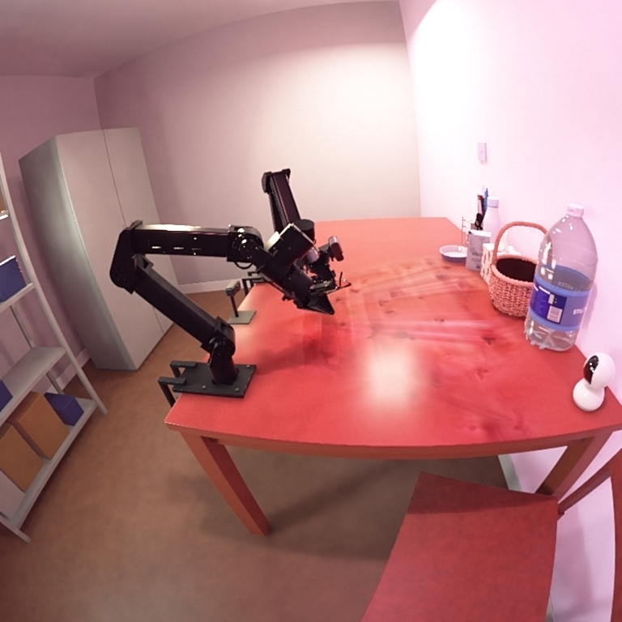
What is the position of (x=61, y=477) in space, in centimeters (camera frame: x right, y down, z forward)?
(-141.7, 94.4, 124.1)

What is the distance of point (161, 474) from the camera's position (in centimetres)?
131.0

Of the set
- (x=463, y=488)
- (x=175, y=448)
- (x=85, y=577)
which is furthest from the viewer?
(x=175, y=448)

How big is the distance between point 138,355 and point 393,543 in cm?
198.5

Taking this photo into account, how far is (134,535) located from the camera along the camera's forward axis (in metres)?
1.003

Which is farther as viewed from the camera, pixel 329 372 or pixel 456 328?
pixel 456 328

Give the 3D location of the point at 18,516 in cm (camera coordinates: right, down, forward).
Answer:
(-147.8, 103.6, 87.2)

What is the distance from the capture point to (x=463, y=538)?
56.7 cm

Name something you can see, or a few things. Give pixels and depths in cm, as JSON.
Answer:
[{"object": "large clear water bottle", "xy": [570, 283], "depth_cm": 55.6}, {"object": "wicker basket", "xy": [515, 295], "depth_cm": 76.9}, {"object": "round dish", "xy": [456, 257], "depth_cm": 117.5}]

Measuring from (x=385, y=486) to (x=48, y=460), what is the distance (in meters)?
1.778

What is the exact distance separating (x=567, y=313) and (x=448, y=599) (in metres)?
0.709

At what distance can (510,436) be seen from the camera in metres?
0.494

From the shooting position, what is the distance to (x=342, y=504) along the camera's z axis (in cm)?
112.4

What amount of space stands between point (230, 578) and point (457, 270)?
146.6 centimetres

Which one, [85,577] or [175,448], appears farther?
[175,448]

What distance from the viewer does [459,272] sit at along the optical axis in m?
1.120

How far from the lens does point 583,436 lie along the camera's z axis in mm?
452

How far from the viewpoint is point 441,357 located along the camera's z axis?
72.9 centimetres
